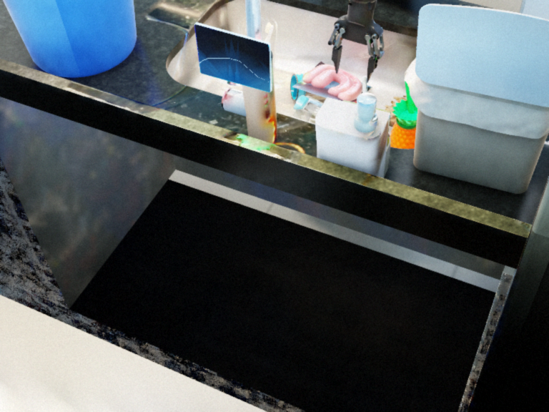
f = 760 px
Prompt: Need depth of the grey soap dispenser near column 333, row 139 from the camera.
Response: ~1.1m

Prompt: What distance separates the dark rectangular panel near column 247, row 57 from the camera?
Response: ~1.1m

Prompt: Give me the depth of the trash bin liner near column 432, row 106.
Response: ~1.1m

Prompt: How far into the scene is the grey trash bin near column 474, row 43, counting from the camera?
Response: ~1.0m

Prompt: Figure out whether point column 305, row 313 or point column 281, row 71 is nearer the camera.
Response: point column 281, row 71

Prompt: In three-dimensional space, how far apart are point column 212, row 361 and the trash bin liner near column 432, row 106?
Response: ~1.0m

Prompt: distance from camera to point column 312, row 379?
Response: ~1.9m

Prompt: How far back from the lens is point column 111, row 5?
Response: ~1.4m

